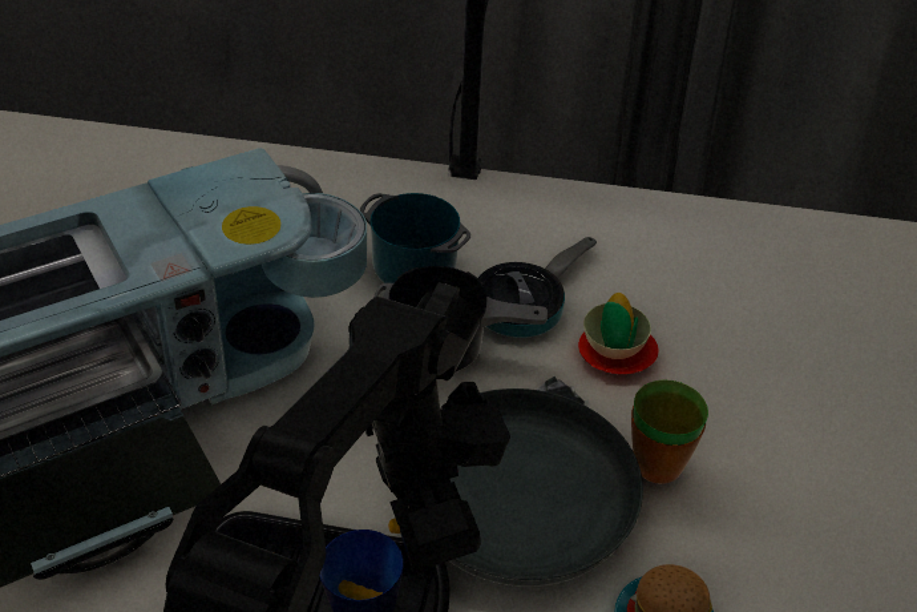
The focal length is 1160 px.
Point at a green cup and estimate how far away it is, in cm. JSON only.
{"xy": [663, 417], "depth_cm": 126.6}
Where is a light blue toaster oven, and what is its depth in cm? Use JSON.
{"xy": [180, 269], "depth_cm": 118.1}
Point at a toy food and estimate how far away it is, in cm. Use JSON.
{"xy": [618, 307], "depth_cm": 137.5}
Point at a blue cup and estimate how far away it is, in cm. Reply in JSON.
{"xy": [370, 563], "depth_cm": 111.4}
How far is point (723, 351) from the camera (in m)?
1.417
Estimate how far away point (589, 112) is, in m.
2.031
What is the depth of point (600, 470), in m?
1.258
